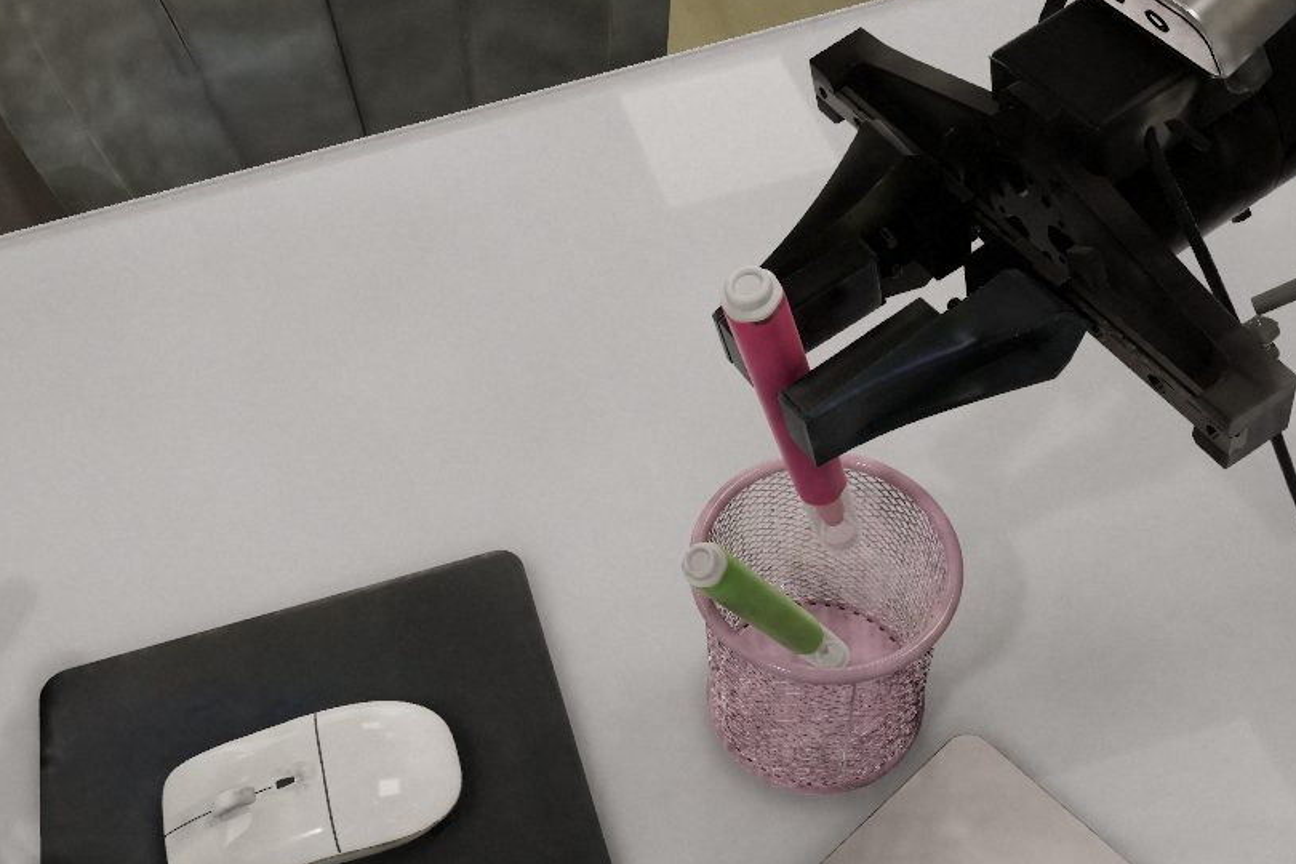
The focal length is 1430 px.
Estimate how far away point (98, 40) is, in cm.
95.0
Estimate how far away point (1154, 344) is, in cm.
33.3
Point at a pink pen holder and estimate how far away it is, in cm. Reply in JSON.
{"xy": [879, 676], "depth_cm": 43.7}
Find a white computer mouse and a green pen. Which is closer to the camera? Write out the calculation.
White computer mouse: pixel (402, 786), depth ~ 50.0 cm
Green pen: pixel (704, 568), depth ~ 43.4 cm
Compare the depths: 43.4 < 50.0
Closer to the camera: green pen
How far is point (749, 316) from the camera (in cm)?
32.6
